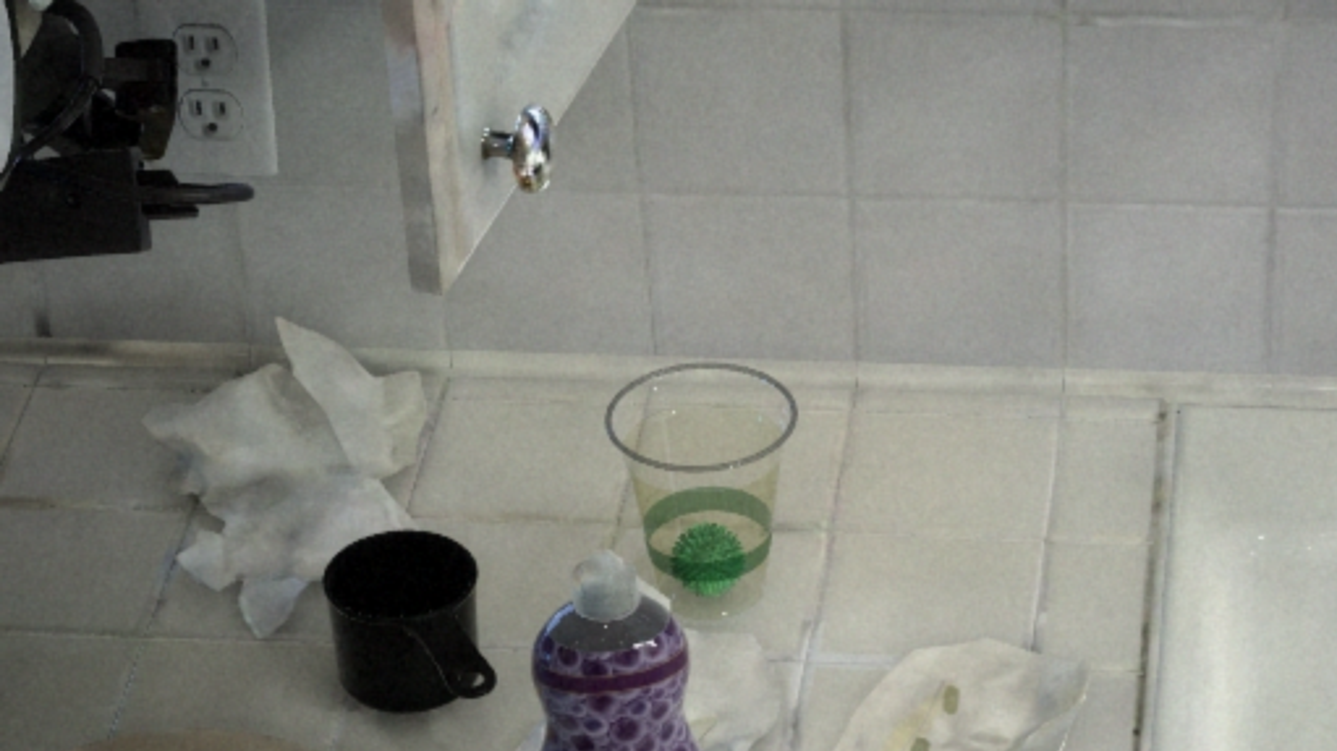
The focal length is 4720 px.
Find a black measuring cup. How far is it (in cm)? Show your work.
Location: (372, 587)
Edges: (391, 531), (423, 711)
Span in pixels = sqrt((423 - 391)^2 + (711 - 531)^2) = 183 px
True span ≈ 9.4 cm
Depth = focal length * true span / span in pixels = 4720 * 9.4 / 183 = 242.4 cm
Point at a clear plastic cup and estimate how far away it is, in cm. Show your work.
Location: (686, 438)
Edges: (684, 363), (761, 603)
Span in pixels = sqrt((761 - 684)^2 + (603 - 363)^2) = 252 px
True span ≈ 12.6 cm
Depth = focal length * true span / span in pixels = 4720 * 12.6 / 252 = 236.0 cm
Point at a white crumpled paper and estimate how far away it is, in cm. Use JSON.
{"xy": [276, 493], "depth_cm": 245.3}
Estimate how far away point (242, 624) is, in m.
2.38
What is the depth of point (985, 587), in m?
2.39
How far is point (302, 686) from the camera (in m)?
2.34
